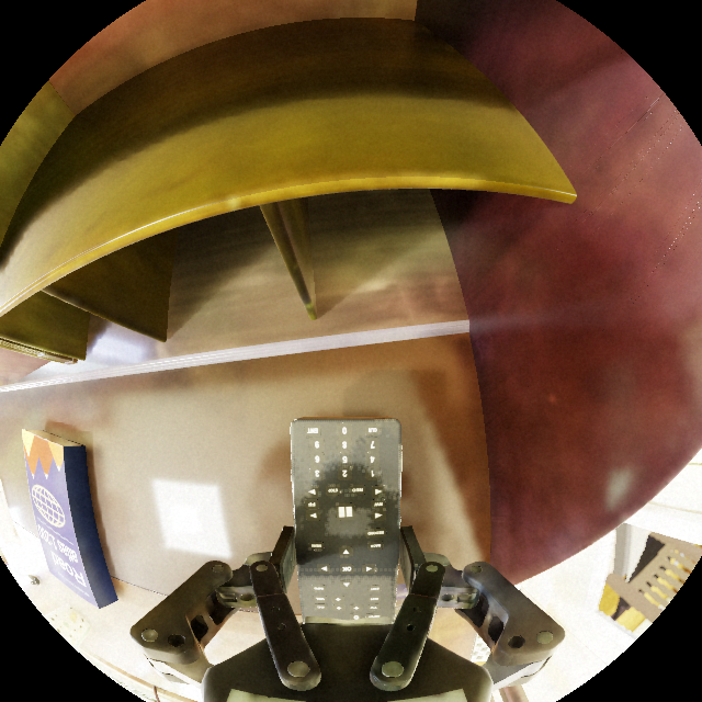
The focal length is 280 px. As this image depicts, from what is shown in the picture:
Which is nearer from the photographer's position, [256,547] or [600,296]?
[600,296]

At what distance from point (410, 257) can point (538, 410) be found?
0.477 ft

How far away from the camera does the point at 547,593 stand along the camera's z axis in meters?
0.489

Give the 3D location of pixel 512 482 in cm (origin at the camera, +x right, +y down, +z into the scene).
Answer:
(10.5, 8.5, 14.7)

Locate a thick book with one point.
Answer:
(66, 465)

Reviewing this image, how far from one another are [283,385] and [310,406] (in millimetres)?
25

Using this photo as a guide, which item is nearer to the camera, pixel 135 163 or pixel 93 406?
pixel 135 163

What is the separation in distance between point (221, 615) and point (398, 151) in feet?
0.626

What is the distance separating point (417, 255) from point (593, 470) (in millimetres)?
188

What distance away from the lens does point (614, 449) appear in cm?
6.8

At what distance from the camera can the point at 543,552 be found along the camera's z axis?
0.338ft

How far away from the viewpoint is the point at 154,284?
0.180m

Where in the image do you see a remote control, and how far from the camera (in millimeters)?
[337,498], 129 millimeters

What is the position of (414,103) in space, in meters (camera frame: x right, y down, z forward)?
(0.025, -0.099, 0.079)

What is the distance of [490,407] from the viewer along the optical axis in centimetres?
17.7

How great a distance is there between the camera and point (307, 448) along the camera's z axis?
134 mm

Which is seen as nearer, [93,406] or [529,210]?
[529,210]

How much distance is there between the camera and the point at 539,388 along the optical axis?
12.1 cm

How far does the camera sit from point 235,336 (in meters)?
0.196
